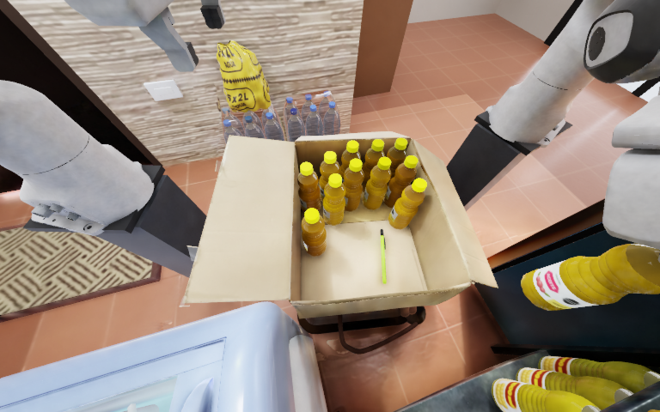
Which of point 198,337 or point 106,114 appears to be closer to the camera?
point 198,337

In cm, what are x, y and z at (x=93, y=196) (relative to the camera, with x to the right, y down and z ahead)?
(-42.9, -1.8, 39.6)

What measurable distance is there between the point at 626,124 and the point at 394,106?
169.6 cm

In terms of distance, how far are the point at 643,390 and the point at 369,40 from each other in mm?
1770

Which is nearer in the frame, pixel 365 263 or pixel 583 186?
pixel 365 263

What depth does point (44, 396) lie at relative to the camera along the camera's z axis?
198 mm

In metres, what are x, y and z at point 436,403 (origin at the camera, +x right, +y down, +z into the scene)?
(0.288, 0.534, 0.588)

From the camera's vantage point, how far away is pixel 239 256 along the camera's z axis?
400 millimetres

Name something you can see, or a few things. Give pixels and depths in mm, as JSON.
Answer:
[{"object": "oil bottle", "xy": [580, 282], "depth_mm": 286}, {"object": "light blue chest freezer", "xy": [270, 347], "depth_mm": 223}]

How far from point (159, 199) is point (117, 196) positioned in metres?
0.083

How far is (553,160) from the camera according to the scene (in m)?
1.423

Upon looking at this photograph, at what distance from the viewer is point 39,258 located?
3.405 feet

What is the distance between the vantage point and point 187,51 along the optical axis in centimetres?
18.5

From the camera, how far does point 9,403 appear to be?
196 mm

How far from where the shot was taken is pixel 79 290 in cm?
96.7

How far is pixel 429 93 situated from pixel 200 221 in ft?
6.299

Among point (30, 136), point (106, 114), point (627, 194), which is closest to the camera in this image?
point (627, 194)

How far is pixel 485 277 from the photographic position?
474 millimetres
